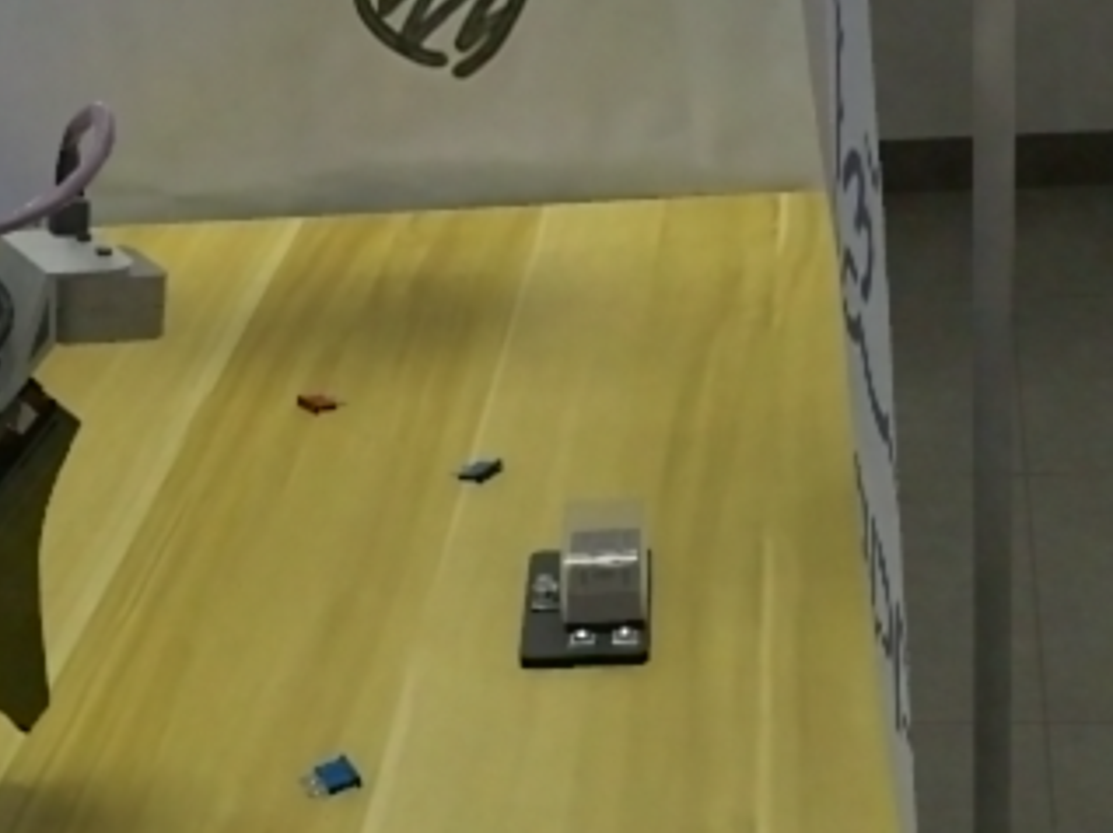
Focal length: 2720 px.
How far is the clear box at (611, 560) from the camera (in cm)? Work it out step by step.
Actual span ≈ 3.3 cm
Opposite edges: (560, 560), (646, 560)
Span in pixels = 646 - 560 = 86 px
Depth = focal length · actual span / span in pixels = 2720 · 3.3 / 86 = 104.4 cm
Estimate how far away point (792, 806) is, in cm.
93.6
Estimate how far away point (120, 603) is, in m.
1.142
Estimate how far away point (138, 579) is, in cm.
116.3
